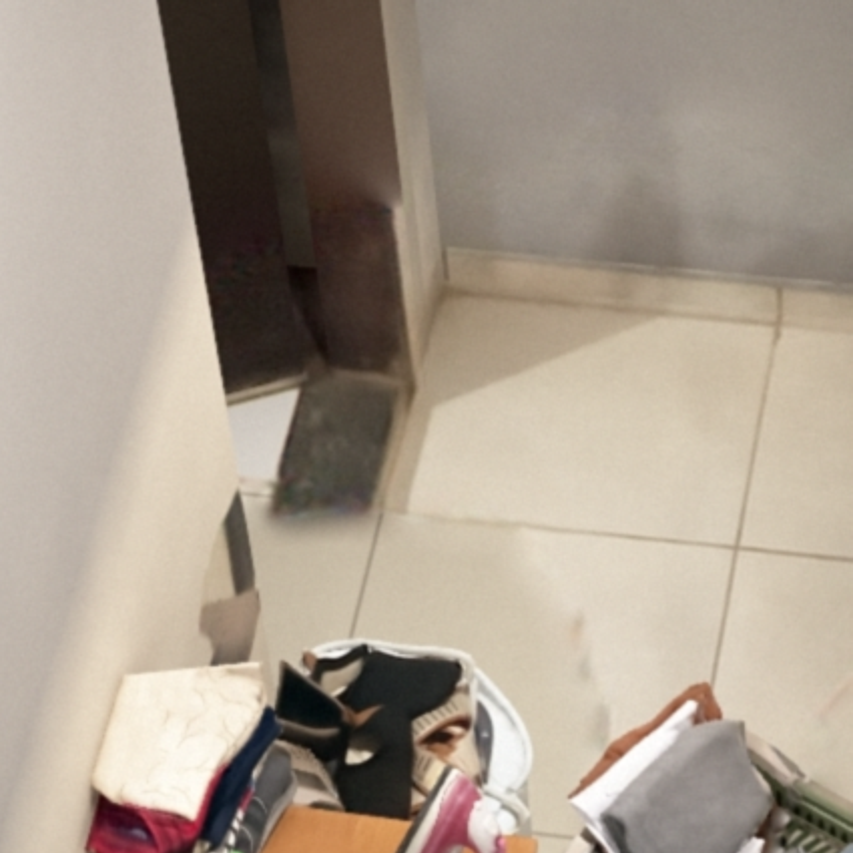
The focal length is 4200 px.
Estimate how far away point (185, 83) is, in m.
5.726
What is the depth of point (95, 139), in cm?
424.1
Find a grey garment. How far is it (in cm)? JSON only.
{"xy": [661, 849], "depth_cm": 455.2}
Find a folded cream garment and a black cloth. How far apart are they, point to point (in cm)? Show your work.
Folded cream garment: pixel (183, 723), depth ≈ 453.6 cm
Black cloth: pixel (382, 785), depth ≈ 484.9 cm
Offset across the image ≈ 24.1 cm
Depth offset = 484.9 - 453.6 = 31.3 cm
Straight-line distance = √(offset across the image² + depth offset²) = √(24.1² + 31.3²) = 39.5 cm
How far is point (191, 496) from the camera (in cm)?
483.1
